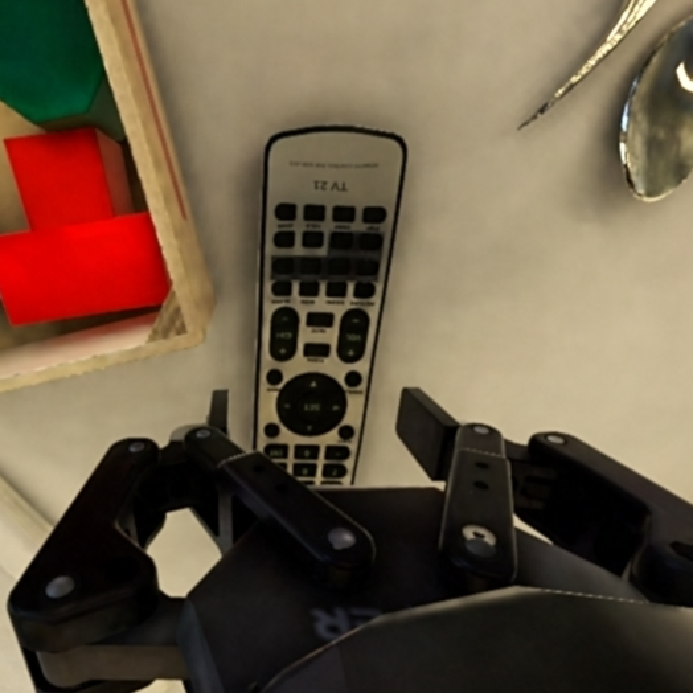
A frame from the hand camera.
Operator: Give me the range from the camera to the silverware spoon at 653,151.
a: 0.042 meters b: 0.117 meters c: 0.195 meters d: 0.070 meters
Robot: c: 0.195 meters
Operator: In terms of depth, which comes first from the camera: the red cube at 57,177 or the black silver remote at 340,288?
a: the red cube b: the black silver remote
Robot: a: the red cube
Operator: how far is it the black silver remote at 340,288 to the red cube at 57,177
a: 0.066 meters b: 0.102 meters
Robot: b: 0.102 meters
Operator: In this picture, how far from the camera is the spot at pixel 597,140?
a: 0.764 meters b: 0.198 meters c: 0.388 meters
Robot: b: 0.198 meters
